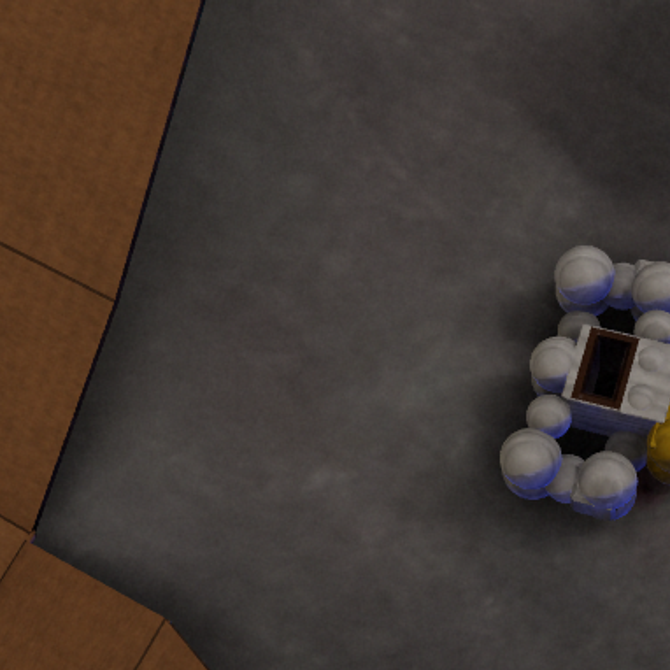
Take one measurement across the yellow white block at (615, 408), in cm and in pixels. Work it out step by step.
Physical size ≈ 6.5 cm
Endpoints: (586, 513), (657, 261)
Apparent size = √((657 - 586)² + (513 - 261)²) = 262 px
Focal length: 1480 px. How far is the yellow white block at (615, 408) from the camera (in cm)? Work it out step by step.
Distance = focal length · physical size / apparent size = 1480 · 6.5 / 262 = 36.7 cm
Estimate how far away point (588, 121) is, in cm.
40.8
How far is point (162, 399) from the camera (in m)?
0.401
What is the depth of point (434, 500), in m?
0.378
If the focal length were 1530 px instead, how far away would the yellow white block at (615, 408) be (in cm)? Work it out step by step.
Distance = focal length · physical size / apparent size = 1530 · 6.5 / 262 = 38.0 cm
